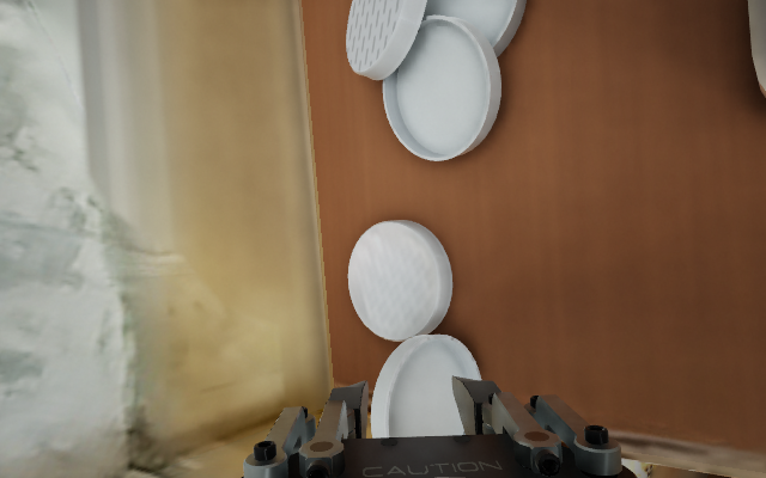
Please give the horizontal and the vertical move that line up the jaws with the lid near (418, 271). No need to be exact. right 1 cm; up 5 cm
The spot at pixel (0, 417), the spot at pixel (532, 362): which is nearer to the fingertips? the spot at pixel (532, 362)
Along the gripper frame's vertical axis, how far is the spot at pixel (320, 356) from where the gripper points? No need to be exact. down 4 cm
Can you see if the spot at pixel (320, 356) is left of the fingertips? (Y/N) Y
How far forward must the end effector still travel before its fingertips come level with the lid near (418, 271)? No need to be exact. approx. 10 cm
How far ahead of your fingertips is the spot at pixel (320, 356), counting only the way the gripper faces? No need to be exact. approx. 22 cm
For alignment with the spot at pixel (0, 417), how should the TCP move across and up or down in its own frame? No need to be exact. left 23 cm; down 3 cm
